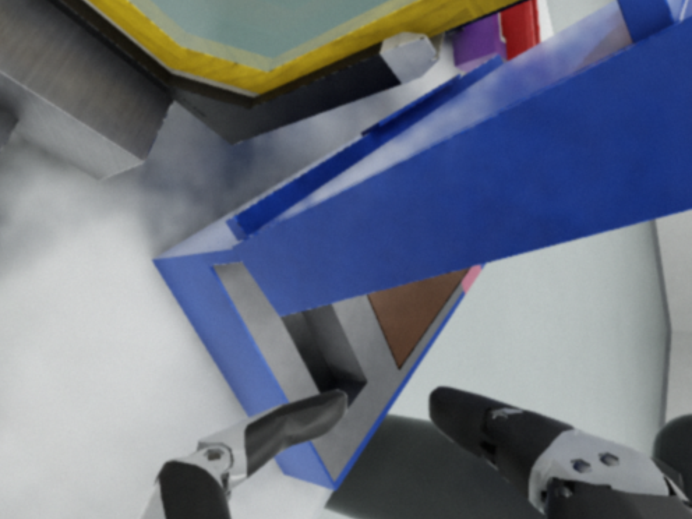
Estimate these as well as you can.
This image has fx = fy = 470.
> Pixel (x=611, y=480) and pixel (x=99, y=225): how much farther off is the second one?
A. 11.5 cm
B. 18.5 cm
A
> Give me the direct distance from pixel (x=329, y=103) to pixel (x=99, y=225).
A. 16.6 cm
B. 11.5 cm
B
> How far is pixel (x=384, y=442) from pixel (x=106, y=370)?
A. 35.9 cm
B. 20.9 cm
A
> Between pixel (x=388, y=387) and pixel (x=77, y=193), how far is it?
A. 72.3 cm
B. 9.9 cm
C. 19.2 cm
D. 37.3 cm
C
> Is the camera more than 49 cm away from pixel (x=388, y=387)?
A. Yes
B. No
B
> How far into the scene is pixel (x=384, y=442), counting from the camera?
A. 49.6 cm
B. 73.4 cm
A
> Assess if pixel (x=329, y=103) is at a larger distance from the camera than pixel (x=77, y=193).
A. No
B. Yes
A
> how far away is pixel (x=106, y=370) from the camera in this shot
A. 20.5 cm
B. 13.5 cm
A
